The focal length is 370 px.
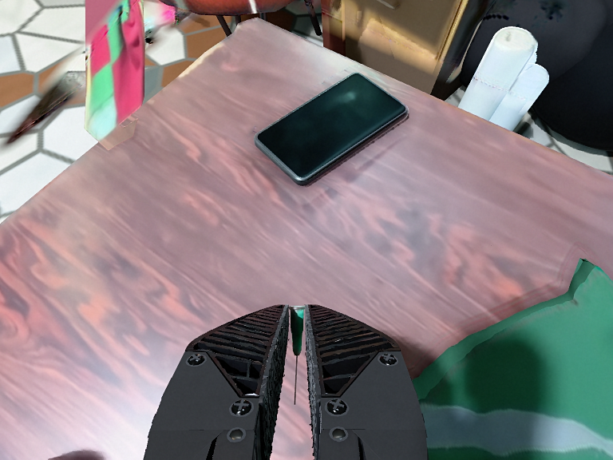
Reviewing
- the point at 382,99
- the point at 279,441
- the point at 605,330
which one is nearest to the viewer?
the point at 279,441

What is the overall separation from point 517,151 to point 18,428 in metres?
0.482

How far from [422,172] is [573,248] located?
0.146 metres

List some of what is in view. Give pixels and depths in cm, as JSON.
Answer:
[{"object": "green needle", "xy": [297, 331], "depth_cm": 15.4}, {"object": "black phone", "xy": [284, 143], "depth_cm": 36.2}]

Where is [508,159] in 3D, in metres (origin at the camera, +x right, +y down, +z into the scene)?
(0.202, -0.071, 0.372)

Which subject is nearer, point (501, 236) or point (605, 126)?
point (501, 236)

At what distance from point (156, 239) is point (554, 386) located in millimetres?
329

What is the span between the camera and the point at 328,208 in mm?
342

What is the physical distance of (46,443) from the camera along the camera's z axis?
0.252 m

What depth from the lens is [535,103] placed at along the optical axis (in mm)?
1223

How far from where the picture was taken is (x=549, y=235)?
33.4 cm

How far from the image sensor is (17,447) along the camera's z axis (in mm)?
251

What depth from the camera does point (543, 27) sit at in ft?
3.358

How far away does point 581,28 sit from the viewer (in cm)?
102.2

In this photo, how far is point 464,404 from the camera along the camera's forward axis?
252mm

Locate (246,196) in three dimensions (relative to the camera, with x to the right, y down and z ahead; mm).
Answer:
(-56, -32, 346)

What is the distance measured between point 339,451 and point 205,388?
37mm

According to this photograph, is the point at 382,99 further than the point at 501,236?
Yes
